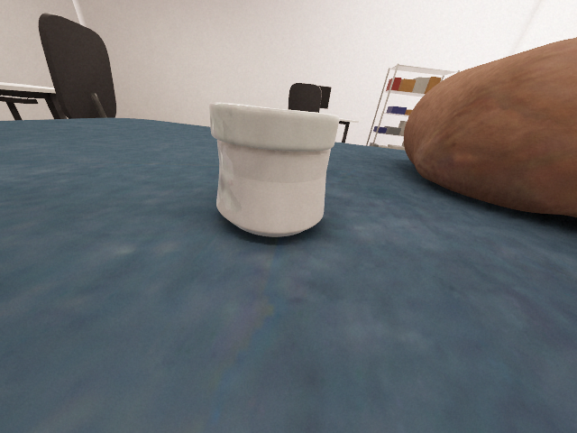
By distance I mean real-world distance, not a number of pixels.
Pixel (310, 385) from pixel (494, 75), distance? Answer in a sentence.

The distance of pixel (310, 385) from pixel (494, 75) is about 218 mm.

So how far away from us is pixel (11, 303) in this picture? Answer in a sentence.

The depth of pixel (11, 303) is 49 mm.

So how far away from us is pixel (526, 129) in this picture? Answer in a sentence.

From the viewpoint of this photo, pixel (526, 129) is 115 mm away.

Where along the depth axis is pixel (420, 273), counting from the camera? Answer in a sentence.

The estimated depth of pixel (420, 273) from the camera is 74 mm.

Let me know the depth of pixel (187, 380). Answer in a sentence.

The distance from the camera to pixel (187, 380) is 39 mm.

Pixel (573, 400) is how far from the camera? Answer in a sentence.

From the lens, pixel (573, 400) is about 43 mm away.

